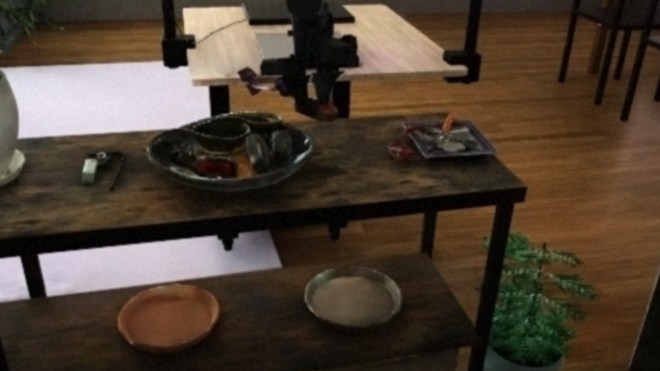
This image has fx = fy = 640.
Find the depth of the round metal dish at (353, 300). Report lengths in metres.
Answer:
Depth: 1.339 m.
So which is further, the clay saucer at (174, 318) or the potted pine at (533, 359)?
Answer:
That would be the potted pine.
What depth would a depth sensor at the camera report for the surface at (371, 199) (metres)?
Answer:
1.027 m or so.
